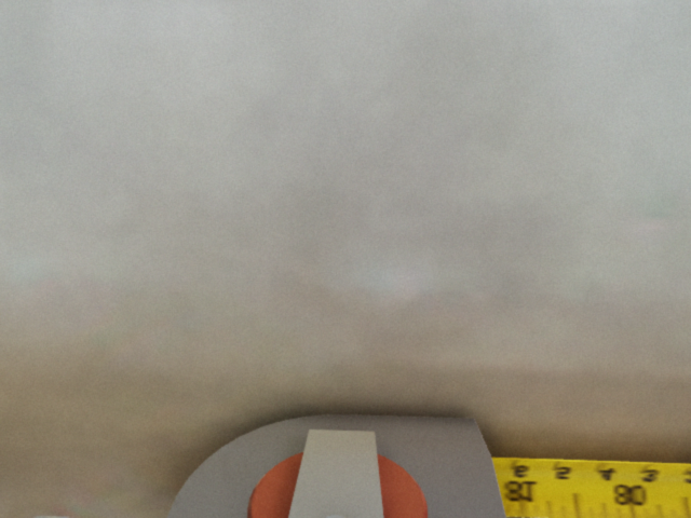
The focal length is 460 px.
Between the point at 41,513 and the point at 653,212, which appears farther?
the point at 41,513

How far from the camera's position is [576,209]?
0.327 feet

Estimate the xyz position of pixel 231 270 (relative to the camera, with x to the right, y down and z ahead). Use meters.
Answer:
(-0.026, 0.003, 0.105)

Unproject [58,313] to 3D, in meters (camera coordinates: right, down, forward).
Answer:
(-0.067, 0.013, 0.109)

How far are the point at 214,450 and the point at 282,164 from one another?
0.07 metres

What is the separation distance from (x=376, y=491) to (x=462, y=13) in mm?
92

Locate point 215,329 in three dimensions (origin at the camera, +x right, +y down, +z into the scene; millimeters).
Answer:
(-30, 16, 108)

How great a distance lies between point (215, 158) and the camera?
0.10 metres

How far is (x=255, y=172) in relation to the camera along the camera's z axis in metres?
0.10

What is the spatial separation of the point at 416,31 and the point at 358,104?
18mm

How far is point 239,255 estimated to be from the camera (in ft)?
0.34

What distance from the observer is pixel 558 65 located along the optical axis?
0.09 m

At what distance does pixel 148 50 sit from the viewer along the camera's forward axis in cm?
9.6

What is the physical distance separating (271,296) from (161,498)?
6.1 cm

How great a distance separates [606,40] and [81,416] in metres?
0.14

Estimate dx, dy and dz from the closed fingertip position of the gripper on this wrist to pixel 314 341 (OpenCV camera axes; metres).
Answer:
(-0.007, -0.036, 0.025)

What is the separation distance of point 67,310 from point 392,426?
8.0 cm

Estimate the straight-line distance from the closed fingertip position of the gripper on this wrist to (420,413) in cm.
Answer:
3.8

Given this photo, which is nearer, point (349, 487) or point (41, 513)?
point (349, 487)

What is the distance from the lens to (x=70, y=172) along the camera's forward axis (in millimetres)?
102

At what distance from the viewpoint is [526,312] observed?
105 mm

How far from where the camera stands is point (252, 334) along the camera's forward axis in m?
0.11

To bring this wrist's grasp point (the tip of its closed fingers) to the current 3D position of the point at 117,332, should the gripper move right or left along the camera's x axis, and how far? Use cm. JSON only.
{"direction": "left", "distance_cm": 5.4}
